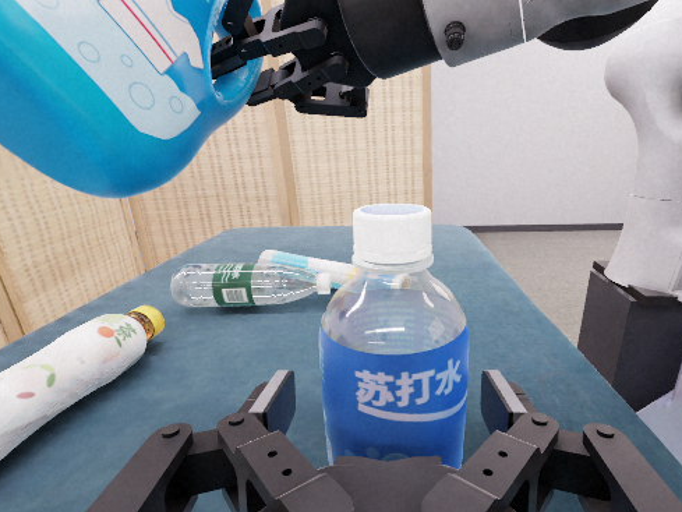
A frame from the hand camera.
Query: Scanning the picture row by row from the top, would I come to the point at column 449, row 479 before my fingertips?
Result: No.
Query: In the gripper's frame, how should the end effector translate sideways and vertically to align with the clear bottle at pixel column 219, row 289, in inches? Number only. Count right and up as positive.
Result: -9.5, -1.2
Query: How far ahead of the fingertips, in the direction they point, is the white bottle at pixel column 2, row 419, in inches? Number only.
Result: 3.5
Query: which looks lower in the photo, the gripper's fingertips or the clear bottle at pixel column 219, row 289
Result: The gripper's fingertips.
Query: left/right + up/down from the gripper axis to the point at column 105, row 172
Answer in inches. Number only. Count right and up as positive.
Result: -5.4, 3.9
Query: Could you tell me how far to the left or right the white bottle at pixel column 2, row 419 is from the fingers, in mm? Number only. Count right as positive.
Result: -291
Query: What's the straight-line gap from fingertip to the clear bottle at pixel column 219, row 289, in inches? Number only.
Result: 16.7
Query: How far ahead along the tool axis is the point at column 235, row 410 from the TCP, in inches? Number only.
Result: 6.0
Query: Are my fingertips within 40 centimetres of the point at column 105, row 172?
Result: Yes.
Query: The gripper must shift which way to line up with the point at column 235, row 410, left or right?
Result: left
